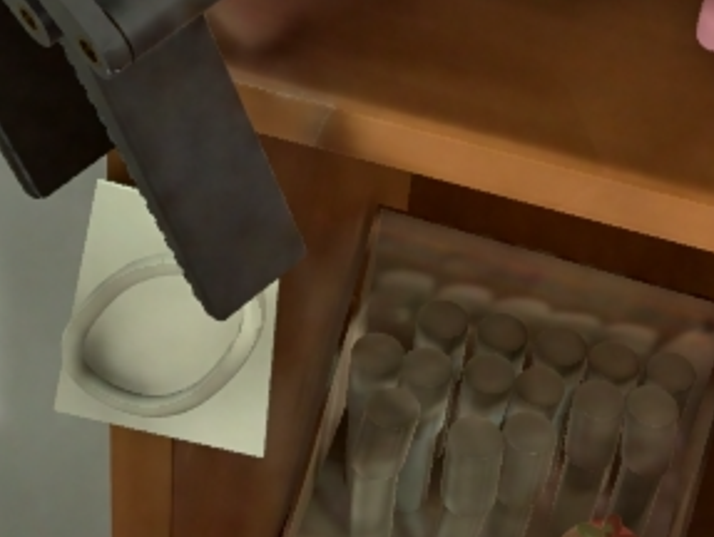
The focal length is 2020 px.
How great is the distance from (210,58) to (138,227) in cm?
17.5

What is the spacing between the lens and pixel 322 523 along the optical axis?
829 mm

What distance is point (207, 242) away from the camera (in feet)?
1.17

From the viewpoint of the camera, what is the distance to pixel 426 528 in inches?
32.72

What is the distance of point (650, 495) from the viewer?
0.80m

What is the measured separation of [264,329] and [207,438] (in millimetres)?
55

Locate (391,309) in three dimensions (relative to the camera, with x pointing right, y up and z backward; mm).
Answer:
(15, -17, -858)

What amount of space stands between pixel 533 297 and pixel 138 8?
0.54 meters

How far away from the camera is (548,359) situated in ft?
2.57

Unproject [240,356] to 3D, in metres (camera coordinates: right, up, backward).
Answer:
(-0.030, -0.023, -0.524)

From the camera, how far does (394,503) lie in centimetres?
81.0

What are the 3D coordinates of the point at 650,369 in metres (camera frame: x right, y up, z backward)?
(0.114, -0.039, -0.783)

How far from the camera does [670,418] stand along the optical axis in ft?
2.51

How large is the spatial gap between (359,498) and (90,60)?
506mm

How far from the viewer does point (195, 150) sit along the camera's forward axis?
0.35m

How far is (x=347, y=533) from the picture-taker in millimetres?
827
